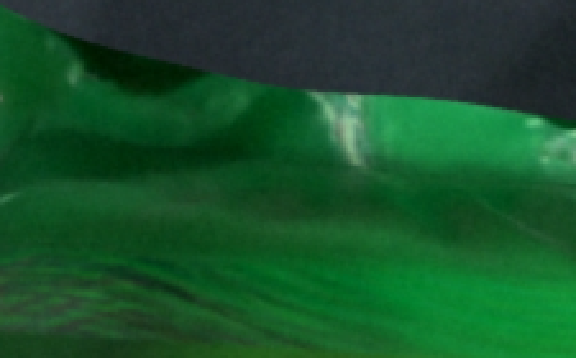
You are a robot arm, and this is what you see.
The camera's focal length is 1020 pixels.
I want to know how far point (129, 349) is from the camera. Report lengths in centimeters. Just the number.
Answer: 11.3
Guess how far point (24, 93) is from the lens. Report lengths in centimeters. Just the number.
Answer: 13.8
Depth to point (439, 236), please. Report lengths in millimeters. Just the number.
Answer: 117
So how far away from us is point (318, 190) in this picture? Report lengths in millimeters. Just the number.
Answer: 128
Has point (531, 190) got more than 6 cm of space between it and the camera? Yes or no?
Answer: yes
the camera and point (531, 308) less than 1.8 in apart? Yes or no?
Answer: no
